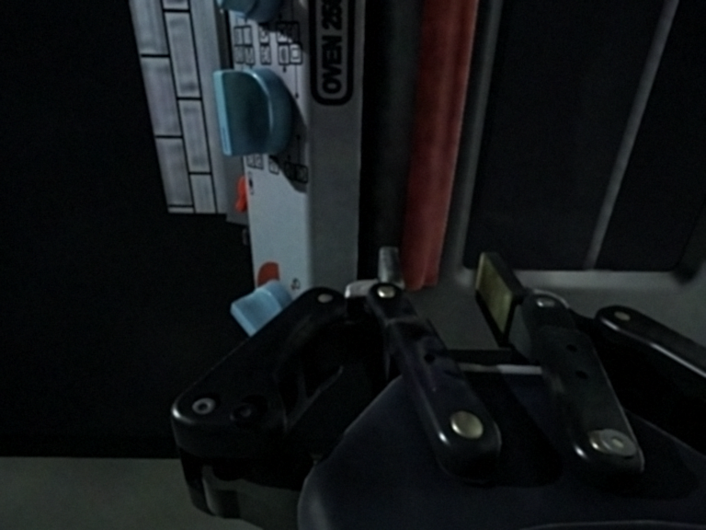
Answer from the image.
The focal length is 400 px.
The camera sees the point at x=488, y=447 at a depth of 68mm.
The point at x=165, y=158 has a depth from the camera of 458mm.
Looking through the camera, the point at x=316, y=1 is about 167mm away.
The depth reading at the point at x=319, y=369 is 120mm.
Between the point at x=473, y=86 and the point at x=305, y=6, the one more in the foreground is the point at x=305, y=6.
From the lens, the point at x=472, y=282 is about 262mm away.
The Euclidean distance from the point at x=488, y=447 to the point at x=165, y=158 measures 479mm.
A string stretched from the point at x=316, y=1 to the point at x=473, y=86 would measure 89mm.
